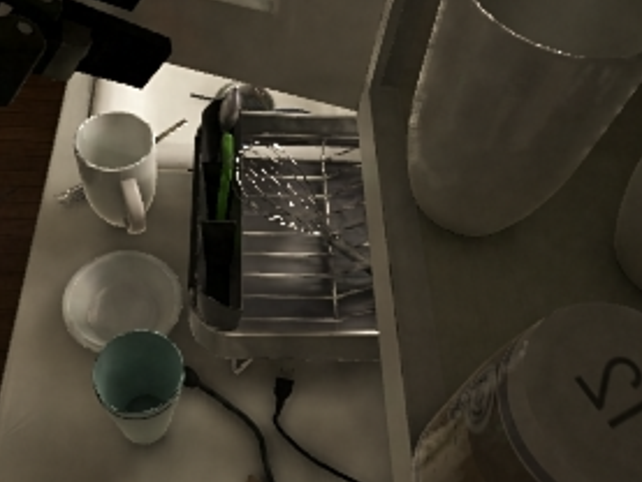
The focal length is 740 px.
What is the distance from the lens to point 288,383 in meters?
0.882

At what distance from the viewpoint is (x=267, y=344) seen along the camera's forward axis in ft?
2.671

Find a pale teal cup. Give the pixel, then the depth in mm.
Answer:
[154,360], 788 mm

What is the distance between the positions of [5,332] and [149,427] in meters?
1.230

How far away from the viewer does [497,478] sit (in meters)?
0.257

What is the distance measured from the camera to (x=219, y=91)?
1394 mm

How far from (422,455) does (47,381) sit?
25.48 inches

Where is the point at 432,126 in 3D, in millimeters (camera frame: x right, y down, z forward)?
(52, -55, 351)

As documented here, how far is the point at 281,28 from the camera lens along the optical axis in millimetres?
409

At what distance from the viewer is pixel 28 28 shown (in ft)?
0.661

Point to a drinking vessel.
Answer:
(559, 38)

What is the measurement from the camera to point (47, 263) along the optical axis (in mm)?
935

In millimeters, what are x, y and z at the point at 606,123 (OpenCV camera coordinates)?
(125, -52, 327)

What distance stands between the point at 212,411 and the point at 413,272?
1.745ft

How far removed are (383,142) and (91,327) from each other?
56.4cm

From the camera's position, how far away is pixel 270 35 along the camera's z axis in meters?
0.415

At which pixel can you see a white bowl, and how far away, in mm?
[107, 286], 916 mm
